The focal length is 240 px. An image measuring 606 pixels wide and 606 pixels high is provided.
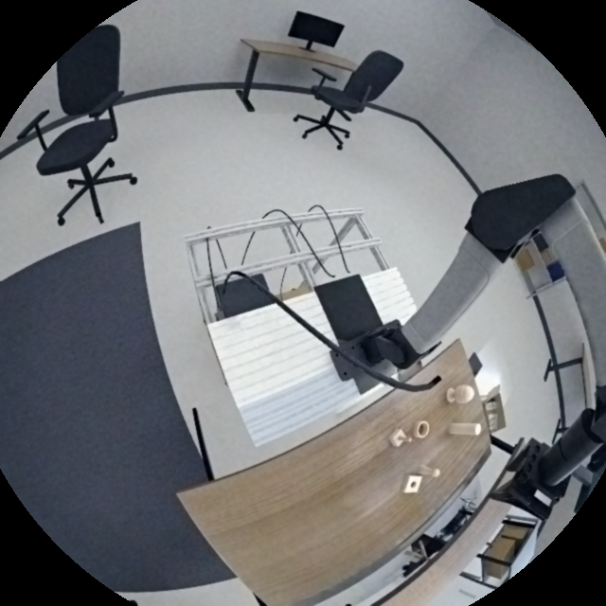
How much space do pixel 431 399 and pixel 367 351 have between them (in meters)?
0.238

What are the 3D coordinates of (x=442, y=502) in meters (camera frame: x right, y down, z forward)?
(0.380, 0.542, 0.404)

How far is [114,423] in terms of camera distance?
2.495ft

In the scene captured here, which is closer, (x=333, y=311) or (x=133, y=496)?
(x=333, y=311)

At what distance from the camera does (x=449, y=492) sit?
0.419 m

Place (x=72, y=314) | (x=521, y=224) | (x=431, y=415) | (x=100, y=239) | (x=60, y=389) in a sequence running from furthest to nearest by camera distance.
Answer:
1. (x=100, y=239)
2. (x=72, y=314)
3. (x=60, y=389)
4. (x=431, y=415)
5. (x=521, y=224)

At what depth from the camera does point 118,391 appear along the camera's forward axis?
2.707 feet

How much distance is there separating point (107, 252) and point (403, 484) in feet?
5.359

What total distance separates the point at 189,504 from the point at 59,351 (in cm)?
116.9

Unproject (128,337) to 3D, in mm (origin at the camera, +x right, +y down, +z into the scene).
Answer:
(-844, 167, 927)

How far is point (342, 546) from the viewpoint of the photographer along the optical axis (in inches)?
12.19

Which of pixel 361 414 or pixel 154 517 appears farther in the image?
pixel 154 517

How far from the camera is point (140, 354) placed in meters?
0.924

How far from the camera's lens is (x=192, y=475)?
80.4 cm

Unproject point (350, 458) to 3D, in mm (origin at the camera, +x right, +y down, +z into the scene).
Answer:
(95, 308, 395)

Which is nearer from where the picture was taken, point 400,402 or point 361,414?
point 361,414

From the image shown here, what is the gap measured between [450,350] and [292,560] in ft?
2.139

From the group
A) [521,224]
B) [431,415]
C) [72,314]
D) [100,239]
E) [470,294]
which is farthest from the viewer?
[100,239]

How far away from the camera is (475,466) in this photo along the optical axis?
0.475 m

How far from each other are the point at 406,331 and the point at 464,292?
0.398 ft

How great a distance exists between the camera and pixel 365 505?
36.2 cm

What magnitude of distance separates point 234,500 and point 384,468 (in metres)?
0.313

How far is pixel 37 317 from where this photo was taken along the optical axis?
2.397 ft
